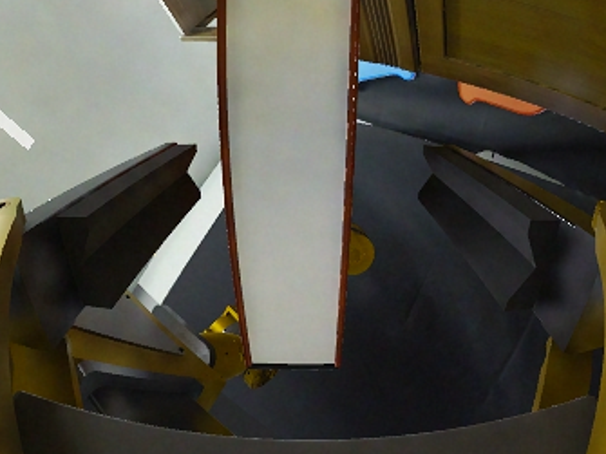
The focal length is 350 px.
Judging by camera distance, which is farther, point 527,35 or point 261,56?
point 527,35

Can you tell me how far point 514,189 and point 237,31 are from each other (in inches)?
3.27

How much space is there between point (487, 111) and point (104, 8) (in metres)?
1.684

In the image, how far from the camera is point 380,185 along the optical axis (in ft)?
3.423

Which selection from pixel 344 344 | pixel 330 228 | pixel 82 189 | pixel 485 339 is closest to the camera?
pixel 82 189

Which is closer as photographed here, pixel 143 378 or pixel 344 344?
pixel 143 378

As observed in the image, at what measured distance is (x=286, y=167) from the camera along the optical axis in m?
0.104

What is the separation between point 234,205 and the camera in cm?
10.9

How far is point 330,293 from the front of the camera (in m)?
0.124

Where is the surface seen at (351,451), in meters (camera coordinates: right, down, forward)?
(0.003, 0.013, 0.018)

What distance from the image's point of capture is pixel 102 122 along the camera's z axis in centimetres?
151.7

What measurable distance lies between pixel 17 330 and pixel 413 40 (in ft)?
1.412

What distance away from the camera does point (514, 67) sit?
0.304 metres

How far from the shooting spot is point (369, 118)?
121.5 cm

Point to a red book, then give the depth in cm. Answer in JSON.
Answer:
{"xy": [277, 118], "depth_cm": 9.7}

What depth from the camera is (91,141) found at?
4.957ft

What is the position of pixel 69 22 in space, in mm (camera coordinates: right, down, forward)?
(-1072, -909, 1140)

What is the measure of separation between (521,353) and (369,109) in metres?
0.930
